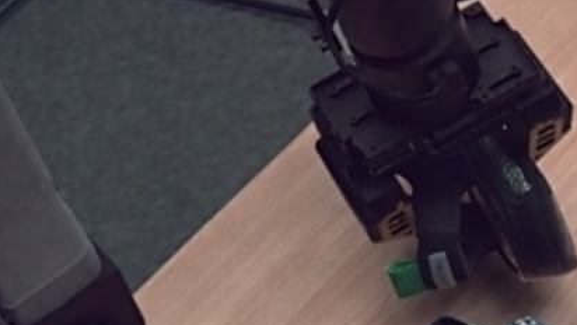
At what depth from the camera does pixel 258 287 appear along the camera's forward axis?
1703 millimetres

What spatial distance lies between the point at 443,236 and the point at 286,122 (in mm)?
1200

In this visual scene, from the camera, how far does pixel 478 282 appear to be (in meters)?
1.701

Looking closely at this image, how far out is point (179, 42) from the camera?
9.549ft

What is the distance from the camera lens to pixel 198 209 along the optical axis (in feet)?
8.955

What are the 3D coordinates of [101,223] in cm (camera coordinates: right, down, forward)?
(-15.7, 5.1, 271.9)

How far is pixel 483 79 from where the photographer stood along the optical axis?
5.185ft

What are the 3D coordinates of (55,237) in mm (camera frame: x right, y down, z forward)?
(-105, 34, 1455)

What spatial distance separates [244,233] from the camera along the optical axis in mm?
1739

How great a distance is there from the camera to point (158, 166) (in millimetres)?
2776

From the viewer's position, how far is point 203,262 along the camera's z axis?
1.721 m

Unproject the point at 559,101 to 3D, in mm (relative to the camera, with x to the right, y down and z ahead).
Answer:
(134, -30, 1590)

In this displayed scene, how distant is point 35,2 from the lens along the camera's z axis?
296.4 centimetres
